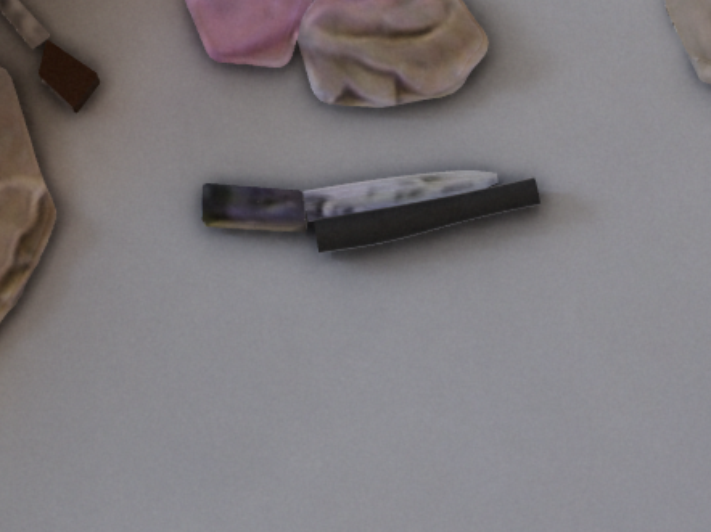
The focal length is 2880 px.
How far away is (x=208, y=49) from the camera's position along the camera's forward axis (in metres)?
1.891

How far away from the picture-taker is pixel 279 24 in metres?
1.885

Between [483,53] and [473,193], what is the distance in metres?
0.098

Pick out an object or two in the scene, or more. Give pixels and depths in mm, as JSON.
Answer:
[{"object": "small dark brown utensil", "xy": [73, 94], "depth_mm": 1885}, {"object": "long narrow utensil", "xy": [345, 201], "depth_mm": 1839}, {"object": "black marker pen", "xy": [509, 193], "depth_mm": 1832}]

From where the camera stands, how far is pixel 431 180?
1.840 meters

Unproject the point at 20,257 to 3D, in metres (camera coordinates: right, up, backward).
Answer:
(-0.216, 0.005, -1.853)

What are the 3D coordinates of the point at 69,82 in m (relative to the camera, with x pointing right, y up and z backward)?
(-0.187, 0.120, -1.888)

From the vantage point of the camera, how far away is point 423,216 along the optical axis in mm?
1831

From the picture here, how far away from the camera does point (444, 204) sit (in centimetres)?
183.2

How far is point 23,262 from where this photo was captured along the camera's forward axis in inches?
72.87

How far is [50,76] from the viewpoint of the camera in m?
1.891

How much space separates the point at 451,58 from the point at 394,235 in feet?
0.416

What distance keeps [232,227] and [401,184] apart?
113mm

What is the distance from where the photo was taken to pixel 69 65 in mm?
1892

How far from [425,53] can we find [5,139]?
10.99 inches
